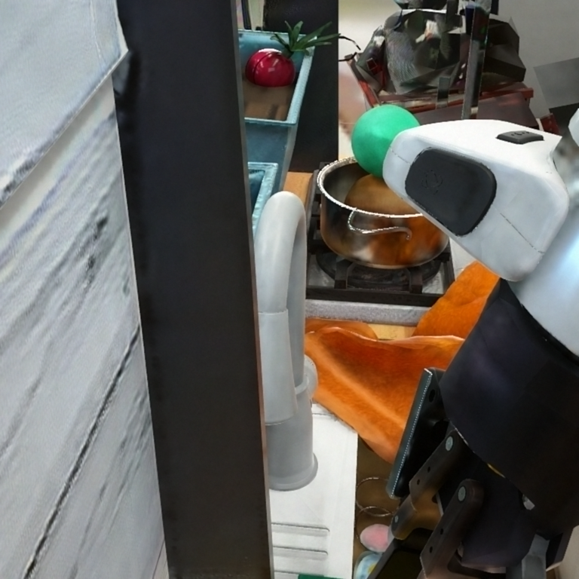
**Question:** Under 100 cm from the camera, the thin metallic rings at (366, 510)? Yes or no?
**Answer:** yes

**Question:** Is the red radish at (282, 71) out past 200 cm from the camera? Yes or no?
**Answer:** no

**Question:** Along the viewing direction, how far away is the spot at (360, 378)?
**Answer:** Estimated at 64.0 cm.

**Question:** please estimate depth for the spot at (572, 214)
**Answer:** Close to 23.0 cm.

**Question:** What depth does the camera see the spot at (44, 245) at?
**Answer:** Somewhere near 20.7 cm.

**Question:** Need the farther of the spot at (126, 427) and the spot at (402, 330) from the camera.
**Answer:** The spot at (402, 330), it's more distant.

